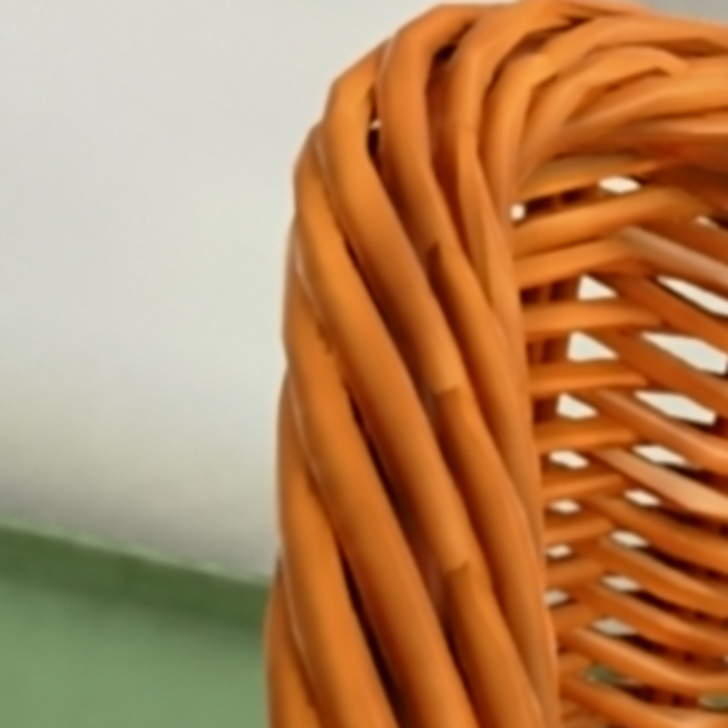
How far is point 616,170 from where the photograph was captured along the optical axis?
14.2 cm

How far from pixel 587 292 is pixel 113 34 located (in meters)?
0.131

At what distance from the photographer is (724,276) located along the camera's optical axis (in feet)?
0.493

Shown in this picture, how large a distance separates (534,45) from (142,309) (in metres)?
0.208

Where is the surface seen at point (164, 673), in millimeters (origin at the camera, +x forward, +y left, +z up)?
(276, 34, -53)

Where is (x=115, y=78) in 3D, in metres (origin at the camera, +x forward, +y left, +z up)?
(0.373, 0.058, 0.067)

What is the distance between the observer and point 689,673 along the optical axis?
17.3 centimetres

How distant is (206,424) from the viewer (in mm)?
320

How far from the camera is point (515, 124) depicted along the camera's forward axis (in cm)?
12.2

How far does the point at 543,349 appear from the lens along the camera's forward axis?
15.2cm

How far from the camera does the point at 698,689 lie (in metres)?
0.173

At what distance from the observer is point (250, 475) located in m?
0.316

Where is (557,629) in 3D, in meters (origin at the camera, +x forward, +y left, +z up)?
(0.166, -0.020, -0.027)

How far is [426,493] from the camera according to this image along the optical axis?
0.095 metres
